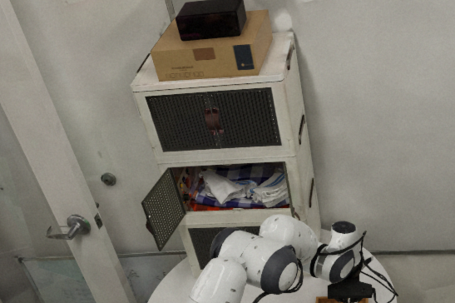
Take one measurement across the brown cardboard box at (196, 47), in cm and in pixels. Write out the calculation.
True span: about 37.3 cm
Edges: (150, 51), (271, 41)
Apparent span = sqrt((271 - 150)^2 + (51 - 41)^2) = 121 px
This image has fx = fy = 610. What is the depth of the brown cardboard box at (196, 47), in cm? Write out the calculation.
Depth = focal length * true span / apparent span = 610 * 37.3 / 121 = 188.0 cm
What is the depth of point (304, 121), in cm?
208.3
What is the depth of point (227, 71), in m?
1.771
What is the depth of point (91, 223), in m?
2.254
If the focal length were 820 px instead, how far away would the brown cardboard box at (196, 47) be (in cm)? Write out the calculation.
Depth = focal length * true span / apparent span = 820 * 37.3 / 121 = 252.8 cm
